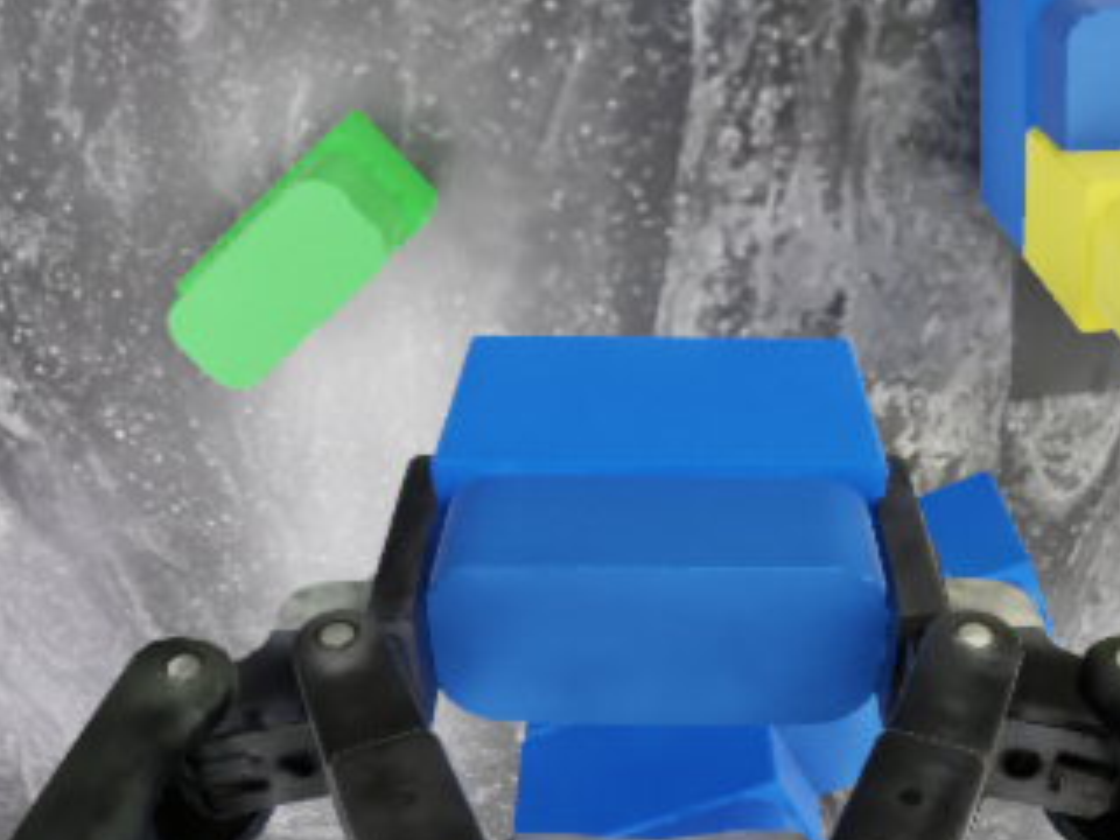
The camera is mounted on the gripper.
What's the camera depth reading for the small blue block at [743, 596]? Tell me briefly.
Its depth is about 14.2 cm.
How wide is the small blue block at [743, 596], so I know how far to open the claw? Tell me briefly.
Probably around 5.6 cm.
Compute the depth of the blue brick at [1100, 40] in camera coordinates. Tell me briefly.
The blue brick at [1100, 40] sits about 21.4 cm away.
